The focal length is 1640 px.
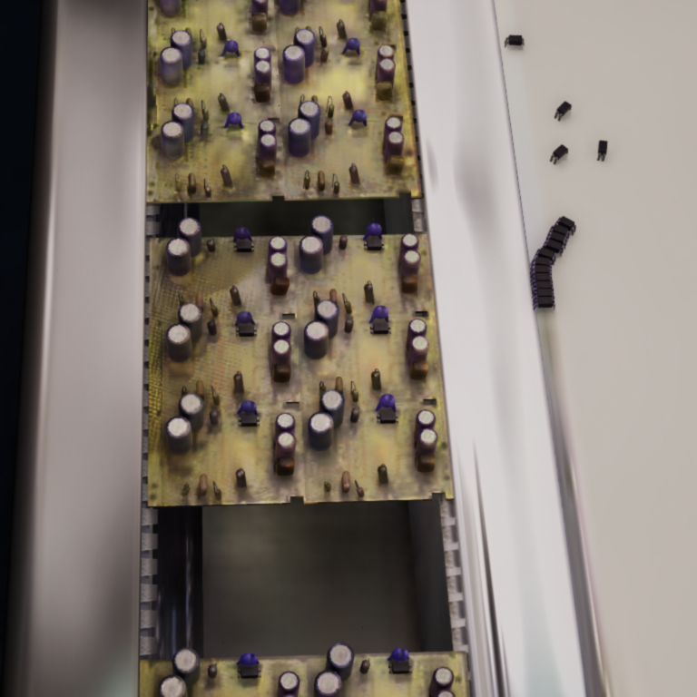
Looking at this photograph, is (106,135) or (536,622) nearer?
(536,622)

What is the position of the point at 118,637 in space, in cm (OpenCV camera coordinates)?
(-10.2, 12.9, 72.8)

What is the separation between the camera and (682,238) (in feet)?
2.818

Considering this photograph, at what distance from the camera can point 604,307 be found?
2.734 ft

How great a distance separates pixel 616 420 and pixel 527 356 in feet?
0.181

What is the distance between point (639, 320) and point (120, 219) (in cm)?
27.1

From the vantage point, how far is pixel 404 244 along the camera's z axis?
2.711 feet

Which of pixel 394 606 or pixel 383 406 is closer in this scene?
pixel 383 406

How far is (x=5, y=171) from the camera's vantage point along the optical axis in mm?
1882

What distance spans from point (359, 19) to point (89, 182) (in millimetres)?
188

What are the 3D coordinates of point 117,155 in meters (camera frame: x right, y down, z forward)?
(-0.122, -0.102, 0.867)

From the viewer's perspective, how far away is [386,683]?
0.726 m

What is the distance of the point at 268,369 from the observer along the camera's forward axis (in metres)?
0.806

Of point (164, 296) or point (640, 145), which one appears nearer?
point (164, 296)

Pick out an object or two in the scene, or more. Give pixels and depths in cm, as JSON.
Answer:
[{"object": "circuit board panel", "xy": [195, 320], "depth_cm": 79.6}]

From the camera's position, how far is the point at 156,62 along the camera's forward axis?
90.4cm

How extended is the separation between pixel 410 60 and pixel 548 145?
96 millimetres

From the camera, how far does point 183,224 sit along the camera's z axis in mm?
825
